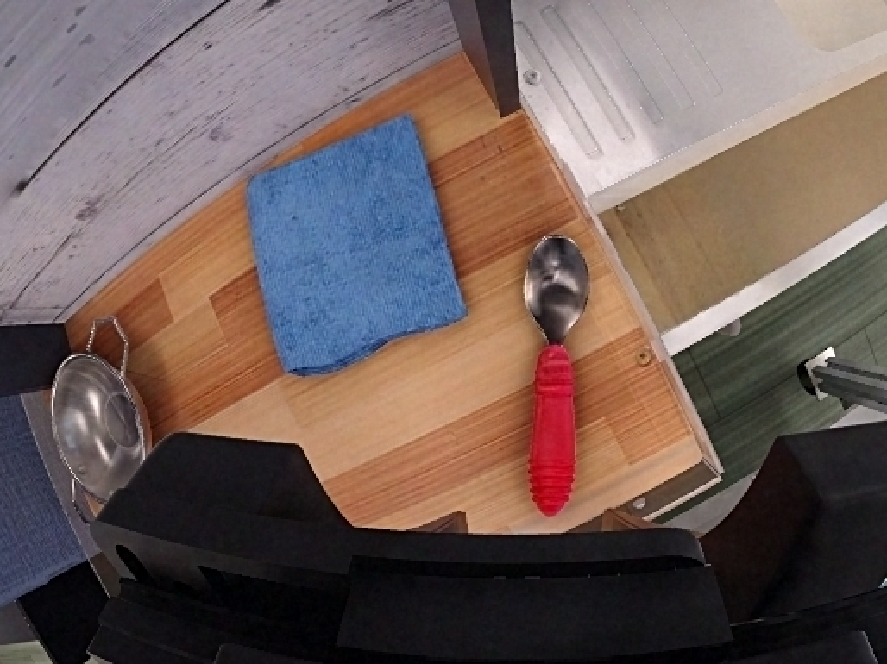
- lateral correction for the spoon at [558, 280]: Right.
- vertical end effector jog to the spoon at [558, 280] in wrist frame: 0.03 meters up.
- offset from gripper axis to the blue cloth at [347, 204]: 0.09 meters left, 0.07 meters up.
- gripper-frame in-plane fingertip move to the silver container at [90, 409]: 0.29 meters left, 0.05 meters down.
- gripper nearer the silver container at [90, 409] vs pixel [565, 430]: Pixel [565, 430].
